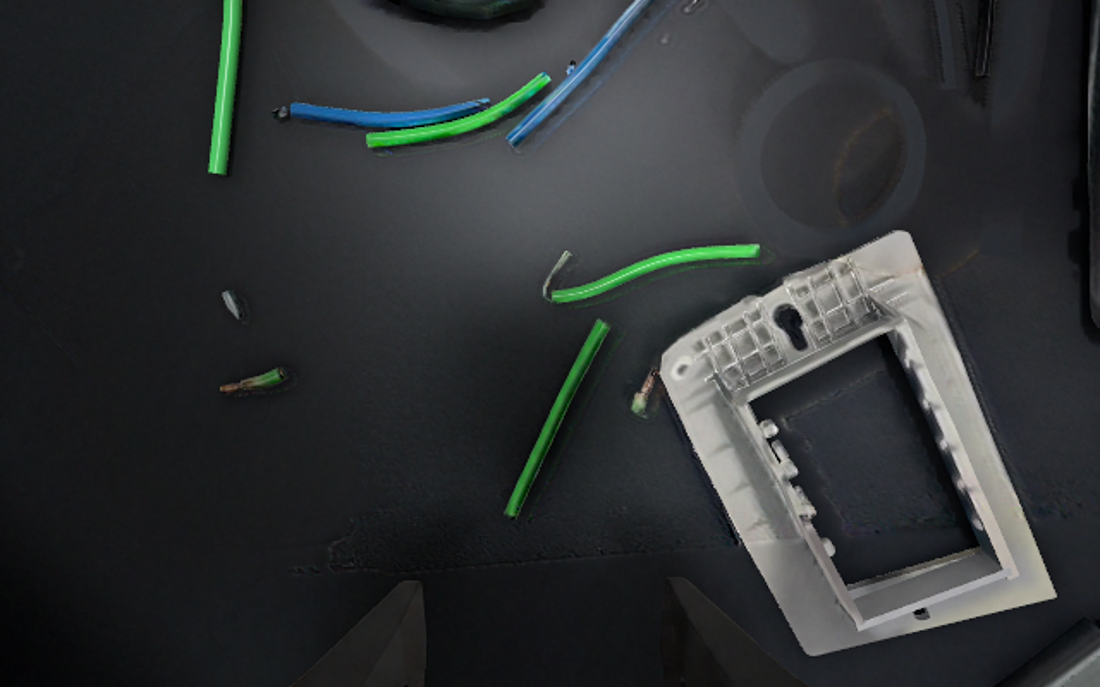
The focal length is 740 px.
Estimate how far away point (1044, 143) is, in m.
0.18
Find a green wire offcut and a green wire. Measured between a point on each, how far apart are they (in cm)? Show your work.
Green wire offcut: at (583, 364), depth ≈ 18.0 cm
Green wire: at (232, 52), depth ≈ 16.9 cm
Offset across the image ≈ 10.8 cm
Depth offset = 18.0 − 16.9 = 1.1 cm
Distance = √(offset across the image² + depth offset²) = √(10.8² + 1.1²) = 10.9 cm
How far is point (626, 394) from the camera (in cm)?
18.7
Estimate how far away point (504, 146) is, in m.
0.18
